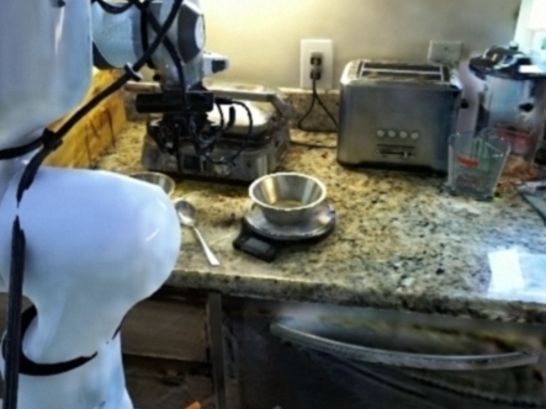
In camera coordinates, the spot at (443, 76) has a depth of 124.2 cm.
Depth-wise, of the silver bowl @ (303, 194) and the spot at (243, 8), the nearer is the silver bowl @ (303, 194).
Going straight from the spot at (455, 101) to the glass measuring cup @ (478, 176) covers 16.2 cm.
Between the glass measuring cup @ (478, 176) and the spot at (6, 21), the nearer to the camera turns out to be the spot at (6, 21).
The camera sees the silver toaster @ (424, 96) at a depth of 121.0 cm.
Measured from the camera, the farther of the silver spoon @ (189, 210) and the spot at (106, 123) is the spot at (106, 123).
Taking depth into account, the silver bowl @ (303, 194) and the silver toaster @ (424, 96) are 33.3 cm apart.
The z-distance from the camera to the spot at (215, 210) is 116.8 cm.
